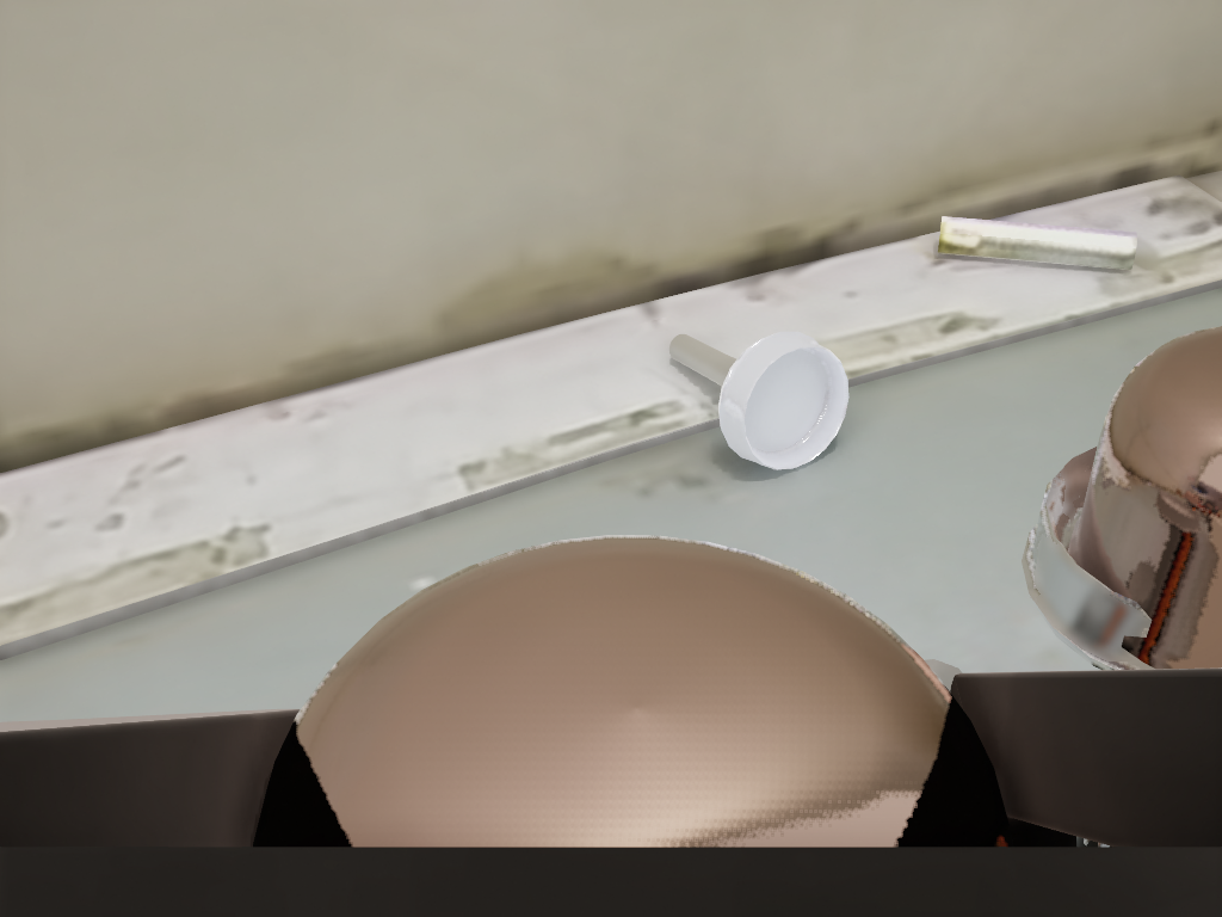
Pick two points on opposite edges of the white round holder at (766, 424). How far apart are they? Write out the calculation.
Physical size ≈ 4.8 cm
Edges: (758, 340), (761, 464)
Size in the image = √((761 − 758)² + (464 − 340)²) = 124 px
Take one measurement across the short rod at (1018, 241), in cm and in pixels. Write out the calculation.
Physical size ≈ 8.9 cm
Edges: (940, 235), (1135, 251)
Size in the image = √((1135 − 940)² + (251 − 235)²) = 196 px
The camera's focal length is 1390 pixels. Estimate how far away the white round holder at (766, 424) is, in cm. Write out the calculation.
Depth = focal length × physical size / size in the image = 1390 × 4.8 / 124 = 53.8 cm
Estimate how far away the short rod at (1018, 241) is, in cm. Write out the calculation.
Depth = focal length × physical size / size in the image = 1390 × 8.9 / 196 = 63.1 cm
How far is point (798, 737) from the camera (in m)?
0.09
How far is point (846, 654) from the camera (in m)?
0.10
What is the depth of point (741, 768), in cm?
8.7
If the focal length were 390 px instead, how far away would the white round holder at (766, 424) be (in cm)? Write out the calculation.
Depth = focal length × physical size / size in the image = 390 × 4.8 / 124 = 15.1 cm
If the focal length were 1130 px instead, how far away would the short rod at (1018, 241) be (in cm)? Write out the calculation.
Depth = focal length × physical size / size in the image = 1130 × 8.9 / 196 = 51.3 cm
